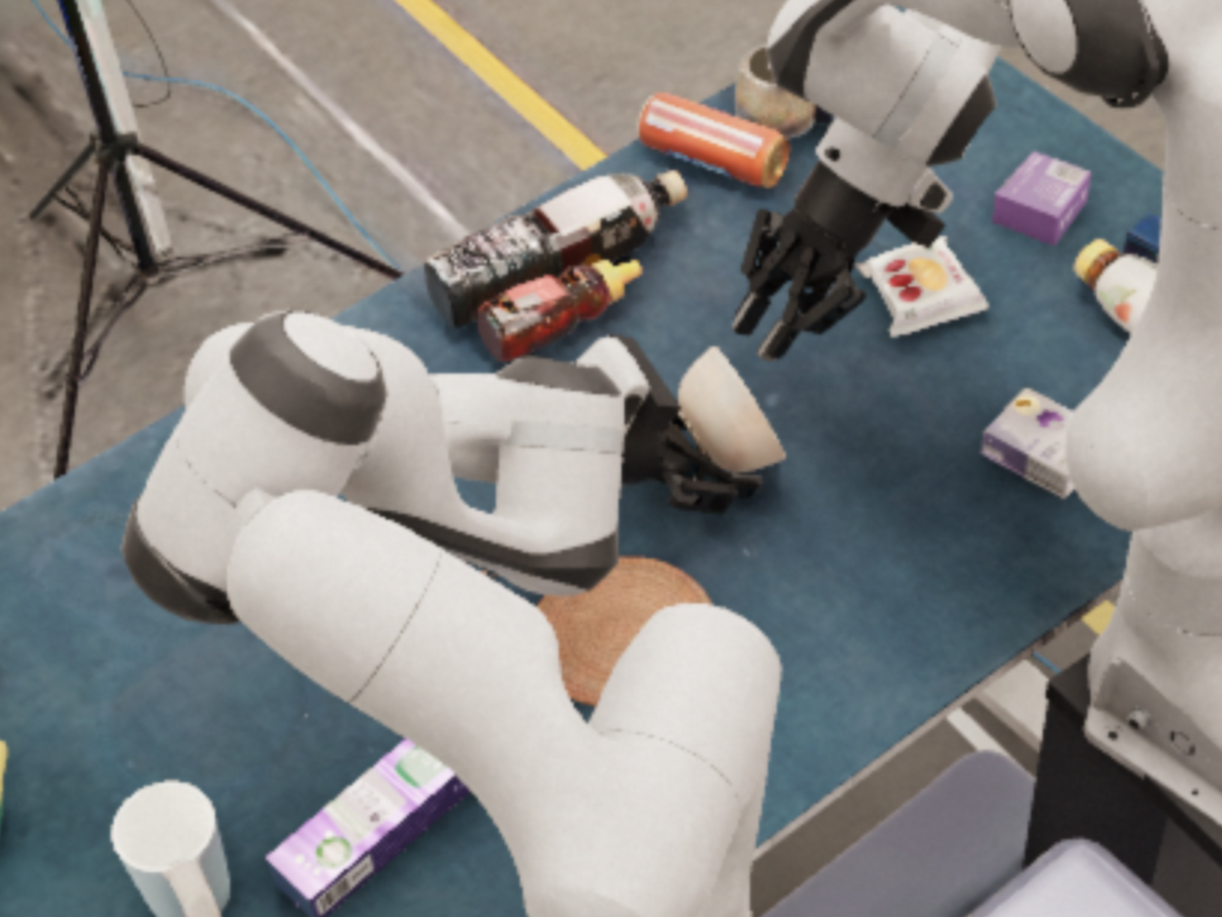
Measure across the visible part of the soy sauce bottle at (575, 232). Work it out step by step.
Actual span ~ 25.3 cm
Opposite edges: (430, 297), (667, 191)
Apparent span = sqrt((667 - 430)**2 + (297 - 191)**2) = 260 px
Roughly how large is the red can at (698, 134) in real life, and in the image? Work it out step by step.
Actual span ~ 15.4 cm
Opposite edges: (639, 114), (785, 165)
Apparent span = sqrt((785 - 639)**2 + (165 - 114)**2) = 155 px
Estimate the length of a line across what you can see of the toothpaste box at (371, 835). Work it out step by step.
Actual span ~ 6.7 cm
Opposite edges: (337, 795), (393, 860)
Apparent span = sqrt((393 - 337)**2 + (860 - 795)**2) = 86 px
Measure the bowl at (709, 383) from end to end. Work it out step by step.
Actual span ~ 10.2 cm
Opposite edges: (691, 367), (754, 468)
Apparent span = sqrt((754 - 691)**2 + (468 - 367)**2) = 119 px
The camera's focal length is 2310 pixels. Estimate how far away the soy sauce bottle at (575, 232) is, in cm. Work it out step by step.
Distance from the camera = focal length * actual span / apparent span = 2310 * 25.3 / 260 = 224.8 cm
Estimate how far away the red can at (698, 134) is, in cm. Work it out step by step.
Distance from the camera = focal length * actual span / apparent span = 2310 * 15.4 / 155 = 229.5 cm
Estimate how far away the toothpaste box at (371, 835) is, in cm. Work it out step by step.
Distance from the camera = focal length * actual span / apparent span = 2310 * 6.7 / 86 = 180.0 cm
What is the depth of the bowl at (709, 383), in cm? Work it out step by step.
Distance from the camera = focal length * actual span / apparent span = 2310 * 10.2 / 119 = 198.0 cm
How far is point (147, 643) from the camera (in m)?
1.984
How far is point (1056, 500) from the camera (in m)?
2.010
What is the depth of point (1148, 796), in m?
1.816
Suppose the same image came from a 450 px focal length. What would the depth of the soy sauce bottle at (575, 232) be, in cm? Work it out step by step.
Distance from the camera = focal length * actual span / apparent span = 450 * 25.3 / 260 = 43.8 cm
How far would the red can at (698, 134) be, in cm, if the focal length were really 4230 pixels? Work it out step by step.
Distance from the camera = focal length * actual span / apparent span = 4230 * 15.4 / 155 = 420.3 cm
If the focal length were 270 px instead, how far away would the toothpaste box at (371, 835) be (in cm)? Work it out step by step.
Distance from the camera = focal length * actual span / apparent span = 270 * 6.7 / 86 = 21.0 cm
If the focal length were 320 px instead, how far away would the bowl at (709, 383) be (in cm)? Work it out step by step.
Distance from the camera = focal length * actual span / apparent span = 320 * 10.2 / 119 = 27.4 cm
